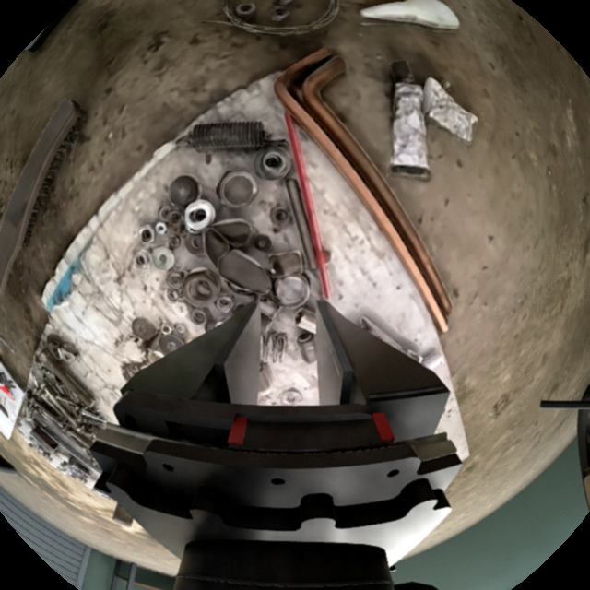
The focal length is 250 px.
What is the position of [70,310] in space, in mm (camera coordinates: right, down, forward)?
(-205, 14, 166)

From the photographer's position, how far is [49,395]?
0.19 metres

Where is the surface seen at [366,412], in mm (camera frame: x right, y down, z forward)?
(15, 24, 46)

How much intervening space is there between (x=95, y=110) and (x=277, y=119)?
14.6 centimetres

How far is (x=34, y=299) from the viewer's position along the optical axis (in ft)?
0.52

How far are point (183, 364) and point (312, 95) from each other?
0.16m

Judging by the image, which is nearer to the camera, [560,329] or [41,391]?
[41,391]

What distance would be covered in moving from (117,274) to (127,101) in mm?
133

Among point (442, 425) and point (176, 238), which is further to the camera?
point (442, 425)

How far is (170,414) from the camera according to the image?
0.04m

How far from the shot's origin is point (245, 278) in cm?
15.2

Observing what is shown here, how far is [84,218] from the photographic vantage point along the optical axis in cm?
14.3

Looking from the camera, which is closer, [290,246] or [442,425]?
[290,246]

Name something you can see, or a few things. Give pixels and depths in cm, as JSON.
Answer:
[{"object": "large hex key", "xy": [385, 227], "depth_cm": 15.5}, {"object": "short dark metal cylinder", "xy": [295, 263], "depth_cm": 15.6}]

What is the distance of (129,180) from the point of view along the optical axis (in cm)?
13.8

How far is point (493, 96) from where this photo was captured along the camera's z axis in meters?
0.13

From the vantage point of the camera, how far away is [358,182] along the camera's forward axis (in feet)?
0.47

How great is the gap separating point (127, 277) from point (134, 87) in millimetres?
147
